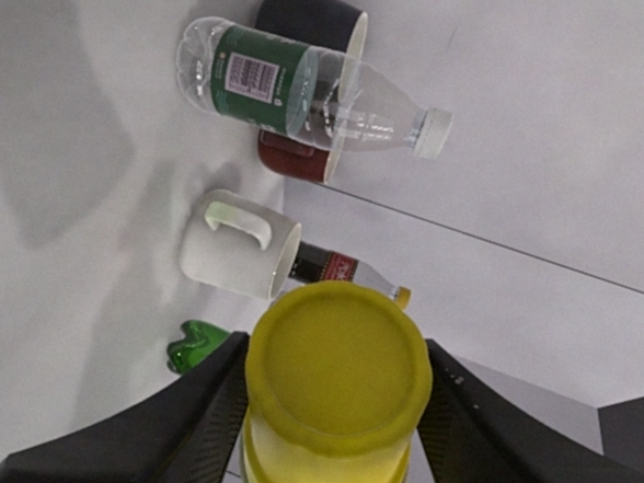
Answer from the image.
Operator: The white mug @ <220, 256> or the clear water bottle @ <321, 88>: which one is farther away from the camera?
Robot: the white mug
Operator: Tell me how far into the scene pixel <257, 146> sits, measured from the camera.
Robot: 40 centimeters
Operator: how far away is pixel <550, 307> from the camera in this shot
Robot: 62 centimeters
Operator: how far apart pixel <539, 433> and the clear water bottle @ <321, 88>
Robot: 19 centimeters
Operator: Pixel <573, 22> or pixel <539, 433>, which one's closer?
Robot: pixel <539, 433>
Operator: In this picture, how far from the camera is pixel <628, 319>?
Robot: 58 centimeters
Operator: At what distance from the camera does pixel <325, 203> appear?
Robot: 60 centimeters
